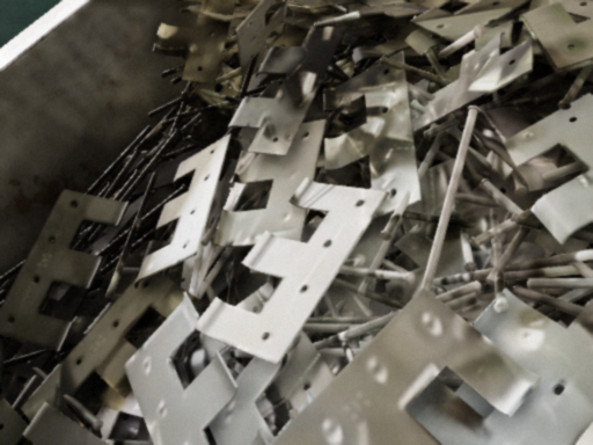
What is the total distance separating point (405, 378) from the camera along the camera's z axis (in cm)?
20.3

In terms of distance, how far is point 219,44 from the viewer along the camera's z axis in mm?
405

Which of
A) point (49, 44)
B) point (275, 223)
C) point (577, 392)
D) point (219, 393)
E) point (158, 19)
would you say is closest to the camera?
point (577, 392)

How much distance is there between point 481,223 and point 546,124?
5.2 cm

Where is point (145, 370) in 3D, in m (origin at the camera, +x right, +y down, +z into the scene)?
(-0.073, 0.072, 0.279)

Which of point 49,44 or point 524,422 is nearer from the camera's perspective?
point 524,422

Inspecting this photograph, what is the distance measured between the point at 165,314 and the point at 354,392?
0.443 feet

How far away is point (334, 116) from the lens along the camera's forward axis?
0.35m

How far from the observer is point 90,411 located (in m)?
0.29

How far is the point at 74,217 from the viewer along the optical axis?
368 millimetres

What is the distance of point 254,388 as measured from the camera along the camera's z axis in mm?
251

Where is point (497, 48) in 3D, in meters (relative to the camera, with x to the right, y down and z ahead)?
(0.098, -0.085, 0.281)

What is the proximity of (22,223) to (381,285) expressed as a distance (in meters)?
0.24

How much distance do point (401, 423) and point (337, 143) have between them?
0.17m

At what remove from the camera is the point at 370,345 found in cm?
21.2

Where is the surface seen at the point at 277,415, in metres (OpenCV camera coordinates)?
(-0.008, 0.085, 0.253)

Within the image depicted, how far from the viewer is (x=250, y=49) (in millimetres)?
381

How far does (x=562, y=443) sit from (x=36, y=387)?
0.865 ft

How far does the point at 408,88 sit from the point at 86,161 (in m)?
0.23

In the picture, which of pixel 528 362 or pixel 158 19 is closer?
pixel 528 362

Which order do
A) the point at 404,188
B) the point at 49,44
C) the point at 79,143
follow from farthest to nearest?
the point at 79,143
the point at 49,44
the point at 404,188

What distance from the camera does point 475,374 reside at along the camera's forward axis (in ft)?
0.65

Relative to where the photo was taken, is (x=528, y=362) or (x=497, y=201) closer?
(x=528, y=362)
